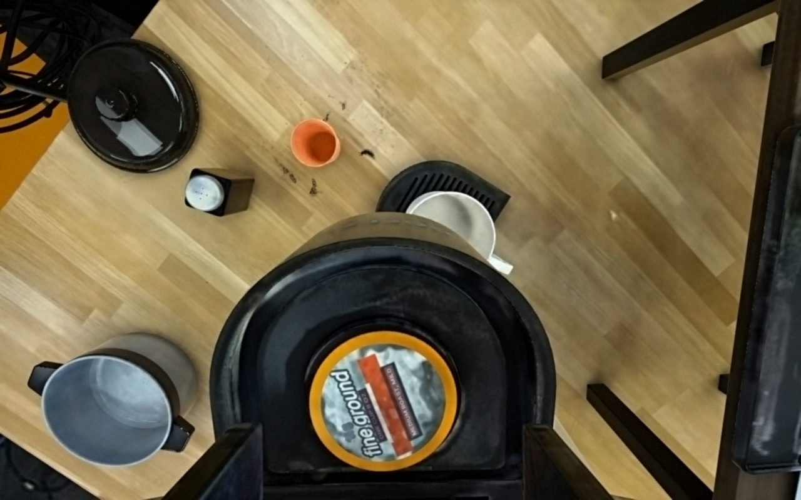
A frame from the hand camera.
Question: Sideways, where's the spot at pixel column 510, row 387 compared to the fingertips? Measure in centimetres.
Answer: 4.3cm to the right

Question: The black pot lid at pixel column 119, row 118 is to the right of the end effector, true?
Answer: no

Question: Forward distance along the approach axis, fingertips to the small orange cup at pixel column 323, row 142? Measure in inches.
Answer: 10.4in

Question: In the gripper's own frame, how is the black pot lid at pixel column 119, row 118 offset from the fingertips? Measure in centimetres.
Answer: 25.2cm to the left, 17.5cm up, 22.6cm forward

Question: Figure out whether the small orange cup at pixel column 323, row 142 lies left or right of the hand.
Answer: left

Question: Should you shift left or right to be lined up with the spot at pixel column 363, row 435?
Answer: left

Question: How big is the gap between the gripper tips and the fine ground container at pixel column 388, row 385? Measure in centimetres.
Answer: 2.0cm

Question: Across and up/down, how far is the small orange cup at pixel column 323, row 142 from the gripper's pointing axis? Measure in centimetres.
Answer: 7.5cm to the left, 16.5cm up

